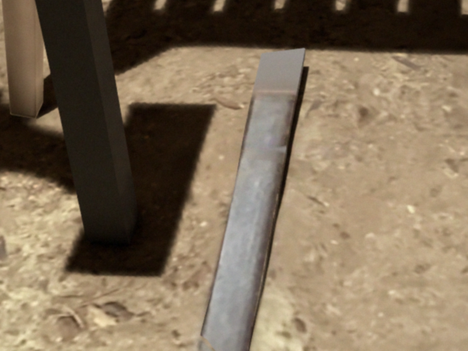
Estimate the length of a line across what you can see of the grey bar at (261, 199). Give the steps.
Real size ≈ 4.5 cm
Edge pixels: (233, 193), (278, 203)
Size in the image = √((278 - 233)² + (203 - 193)²) = 46 px
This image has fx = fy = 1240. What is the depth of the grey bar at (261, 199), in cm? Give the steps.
Distance from the camera = focal length · real size / size in the image = 1240 · 4.5 / 46 = 121.3 cm
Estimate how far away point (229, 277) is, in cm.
111.5
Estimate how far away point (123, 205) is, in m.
1.166
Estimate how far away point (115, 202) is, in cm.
115.5
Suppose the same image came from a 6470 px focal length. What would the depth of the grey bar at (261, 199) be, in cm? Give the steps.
Distance from the camera = focal length · real size / size in the image = 6470 · 4.5 / 46 = 632.9 cm
